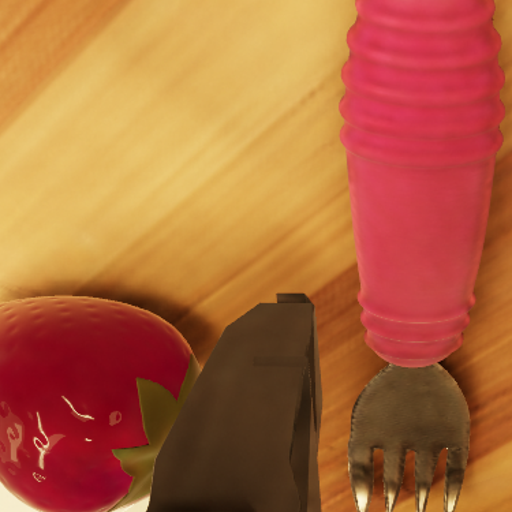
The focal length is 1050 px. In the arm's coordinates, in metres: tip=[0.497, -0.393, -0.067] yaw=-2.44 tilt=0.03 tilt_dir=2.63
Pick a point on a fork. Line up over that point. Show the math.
Fork: at (423, 96)
Where the gripper would land: (452, 238)
Gap right in the picture ≈ -0.004 m
Gap up in the picture ≈ 0.026 m
Picture right, in the arm's axes = (cos(yaw), sin(yaw)) = (cos(-2.44), sin(-2.44)) = (-0.764, -0.645)
Picture up, in the arm's axes = (-sin(yaw), cos(yaw)) = (0.645, -0.764)
Move = gap right × picture right + gap up × picture up = -0.004 × (-0.764, -0.645) + 0.026 × (0.645, -0.764) = (0.020, -0.017) m
Goal = tip + move = (0.497, -0.393) + (0.020, -0.017) = (0.517, -0.410) m
Distance to move = √(0.020² + (-0.017)²) = 0.026 m
Lined up before the move (within 0.02 m)? 0.026 ≥ 0.02, so no
